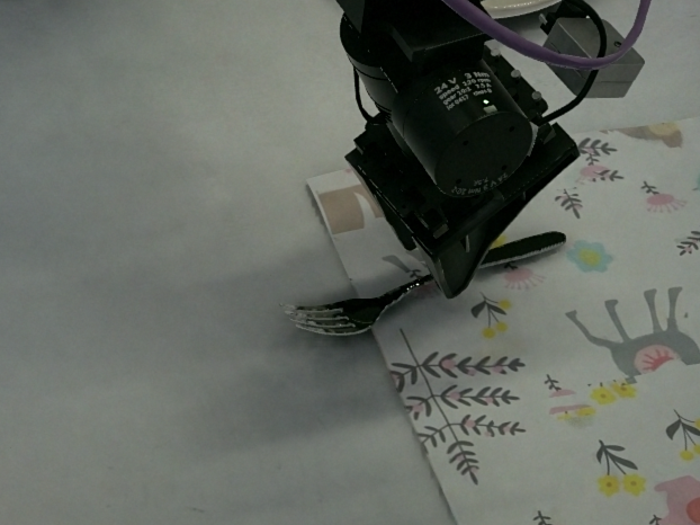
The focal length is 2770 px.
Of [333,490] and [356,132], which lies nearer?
[333,490]

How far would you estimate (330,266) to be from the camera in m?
1.601

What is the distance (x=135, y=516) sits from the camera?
1.454 m

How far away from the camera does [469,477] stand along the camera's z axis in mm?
1489

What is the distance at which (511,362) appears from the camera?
5.090ft

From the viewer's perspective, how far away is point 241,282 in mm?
1586

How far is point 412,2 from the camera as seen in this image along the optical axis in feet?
4.591

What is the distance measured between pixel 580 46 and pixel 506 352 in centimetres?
18.1

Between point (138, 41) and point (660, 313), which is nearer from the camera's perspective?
point (660, 313)

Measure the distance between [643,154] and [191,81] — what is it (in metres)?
0.281

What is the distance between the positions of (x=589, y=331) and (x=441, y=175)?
226 millimetres

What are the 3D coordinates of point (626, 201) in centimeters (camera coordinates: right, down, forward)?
(16.5, -3.7, 165.7)

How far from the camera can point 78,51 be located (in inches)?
67.89

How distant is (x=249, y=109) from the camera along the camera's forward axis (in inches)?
66.75

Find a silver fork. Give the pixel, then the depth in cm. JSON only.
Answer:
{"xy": [353, 309], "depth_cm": 157.0}

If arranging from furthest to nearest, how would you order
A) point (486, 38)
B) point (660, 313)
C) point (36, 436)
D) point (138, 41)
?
point (138, 41)
point (660, 313)
point (36, 436)
point (486, 38)

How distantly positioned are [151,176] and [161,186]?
11 millimetres

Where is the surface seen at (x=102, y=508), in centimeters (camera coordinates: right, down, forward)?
(-13.0, 12.9, 145.7)
